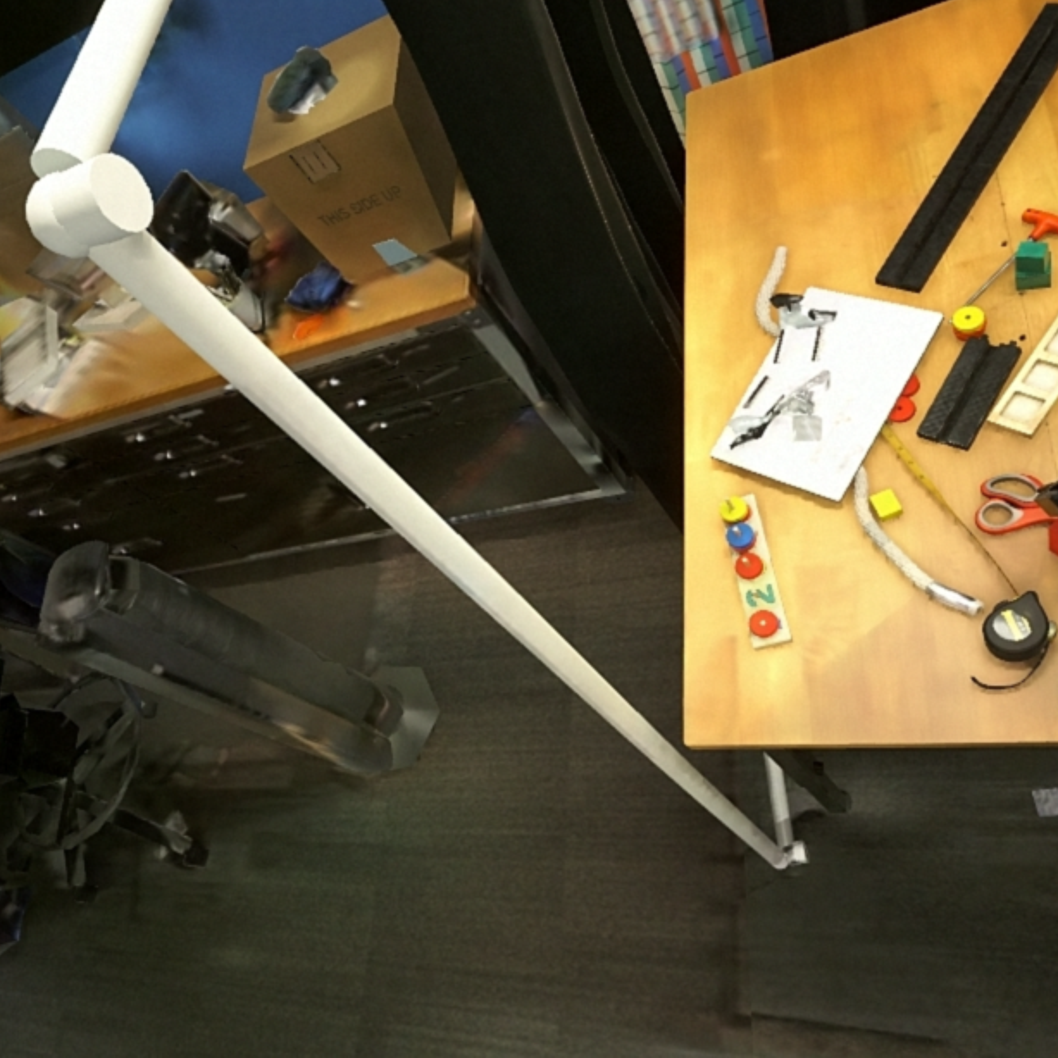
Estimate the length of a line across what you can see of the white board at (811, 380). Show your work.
Actual size ≈ 19.6 cm
Endpoints: (763, 362), (892, 410)
Apparent size = √((892 − 763)² + (410 − 362)²) = 138 px
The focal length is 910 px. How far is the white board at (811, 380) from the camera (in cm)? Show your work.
Depth = focal length × actual size ÷ apparent size = 910 × 19.6 ÷ 138 = 129.2 cm
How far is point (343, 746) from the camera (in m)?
2.175
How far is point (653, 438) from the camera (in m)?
1.844
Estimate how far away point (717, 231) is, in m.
1.497
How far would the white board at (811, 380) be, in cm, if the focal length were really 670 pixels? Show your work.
Depth = focal length × actual size ÷ apparent size = 670 × 19.6 ÷ 138 = 95.2 cm
